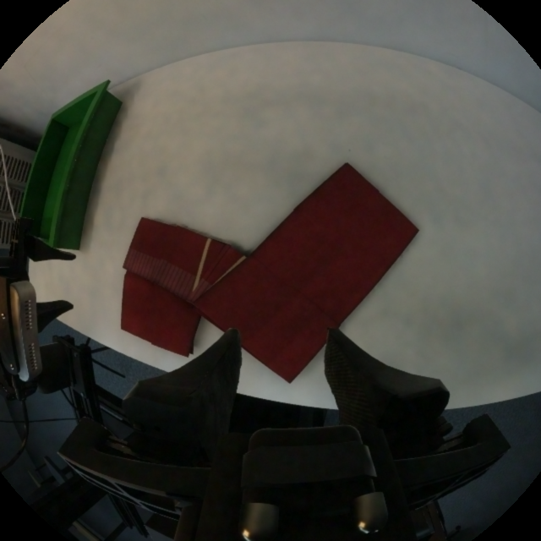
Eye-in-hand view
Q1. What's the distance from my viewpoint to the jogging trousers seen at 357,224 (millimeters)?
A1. Approx. 246 mm.

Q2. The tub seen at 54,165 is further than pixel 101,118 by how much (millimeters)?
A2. Approx. 78 mm.

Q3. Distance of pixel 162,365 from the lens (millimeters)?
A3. Approx. 307 mm.

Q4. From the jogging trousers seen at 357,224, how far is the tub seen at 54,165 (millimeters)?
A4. Approx. 736 mm.

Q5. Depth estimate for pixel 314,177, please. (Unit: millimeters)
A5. Approx. 266 mm.

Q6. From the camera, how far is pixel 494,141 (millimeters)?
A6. Approx. 205 mm.

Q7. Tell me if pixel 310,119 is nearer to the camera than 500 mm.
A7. Yes.

